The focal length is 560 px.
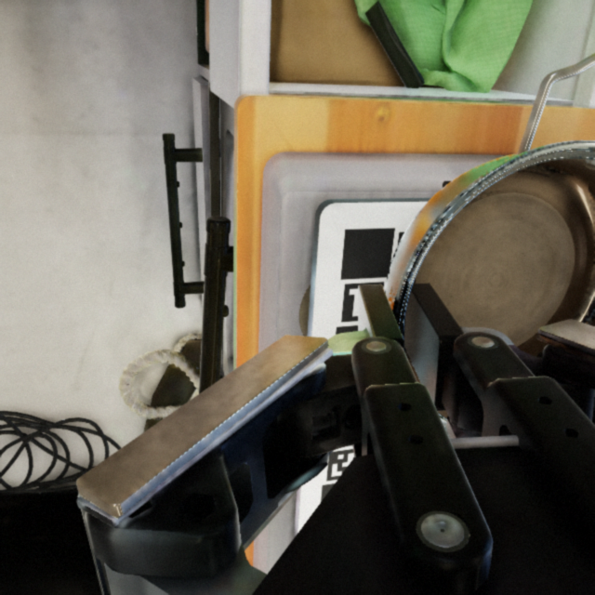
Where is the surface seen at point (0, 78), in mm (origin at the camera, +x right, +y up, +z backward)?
(-368, 272, -693)

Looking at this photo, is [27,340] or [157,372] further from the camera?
[157,372]

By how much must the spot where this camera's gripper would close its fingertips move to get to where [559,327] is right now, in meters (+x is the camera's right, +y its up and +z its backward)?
(0.029, -0.002, 0.049)

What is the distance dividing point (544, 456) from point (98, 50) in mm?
760

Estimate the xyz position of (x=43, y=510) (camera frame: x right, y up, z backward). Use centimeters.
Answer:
(-40.5, -34.0, -89.0)

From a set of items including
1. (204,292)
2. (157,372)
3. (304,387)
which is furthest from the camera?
(157,372)

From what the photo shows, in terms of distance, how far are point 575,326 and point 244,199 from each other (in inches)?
5.99

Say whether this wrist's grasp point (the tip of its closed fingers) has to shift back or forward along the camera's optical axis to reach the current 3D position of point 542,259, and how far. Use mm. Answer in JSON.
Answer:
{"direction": "forward", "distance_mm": 21}

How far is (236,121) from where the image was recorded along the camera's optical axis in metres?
0.229

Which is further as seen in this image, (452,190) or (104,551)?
(452,190)

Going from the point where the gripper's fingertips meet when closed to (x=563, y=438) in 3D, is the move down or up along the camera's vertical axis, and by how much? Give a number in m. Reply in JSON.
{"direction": "down", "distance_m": 0.018}

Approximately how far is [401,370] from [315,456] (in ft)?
0.092

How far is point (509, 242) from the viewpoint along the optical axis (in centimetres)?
18.8

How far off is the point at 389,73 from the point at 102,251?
1.953ft

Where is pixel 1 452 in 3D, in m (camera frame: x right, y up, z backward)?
(-0.467, -0.244, -0.881)

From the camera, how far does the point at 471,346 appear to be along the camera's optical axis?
0.125 metres

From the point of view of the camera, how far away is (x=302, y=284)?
0.807ft

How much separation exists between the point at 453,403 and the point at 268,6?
0.175 m

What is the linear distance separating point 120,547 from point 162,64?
745mm

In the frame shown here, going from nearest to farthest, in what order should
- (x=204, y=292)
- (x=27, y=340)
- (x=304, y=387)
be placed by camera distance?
1. (x=304, y=387)
2. (x=204, y=292)
3. (x=27, y=340)

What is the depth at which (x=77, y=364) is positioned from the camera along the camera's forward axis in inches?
34.13

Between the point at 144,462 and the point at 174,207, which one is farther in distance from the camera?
the point at 174,207

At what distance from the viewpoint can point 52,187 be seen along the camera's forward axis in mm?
756

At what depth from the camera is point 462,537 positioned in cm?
7.1

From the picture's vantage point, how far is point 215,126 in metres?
0.590

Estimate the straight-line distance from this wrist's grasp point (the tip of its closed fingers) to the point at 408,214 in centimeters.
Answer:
5.3

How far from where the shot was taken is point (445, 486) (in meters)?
0.079
